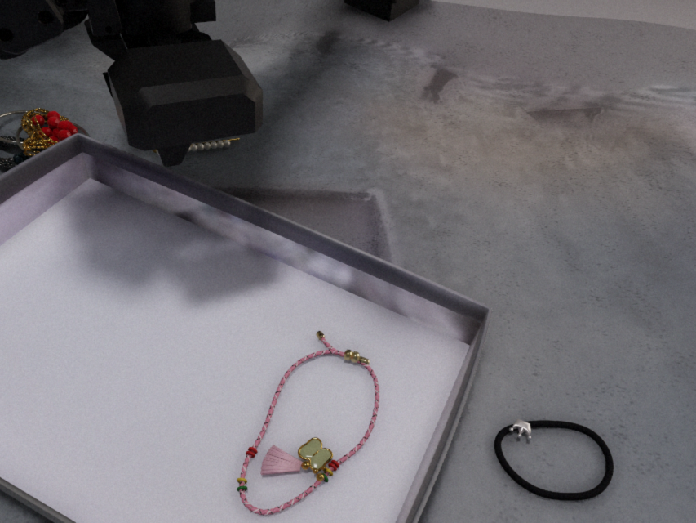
Depth to the pink cord bracelet at column 274, row 456, please. Answer in a sentence. -> I'd say 0.310 m.
What's the camera depth reading for the gold chain at column 52, row 136? Answer in a sentence. -> The camera is 0.449 m from the gold chain at column 52, row 136.
Between pixel column 137, row 118 and the black hair tie at column 505, row 465, which is nearer the lens? Answer in a sentence. -> It looks like pixel column 137, row 118 is nearer.
What's the z-distance of pixel column 232, row 503 from the camera? Answer in a sentence. -> Pixel column 232, row 503 sits about 0.296 m away.
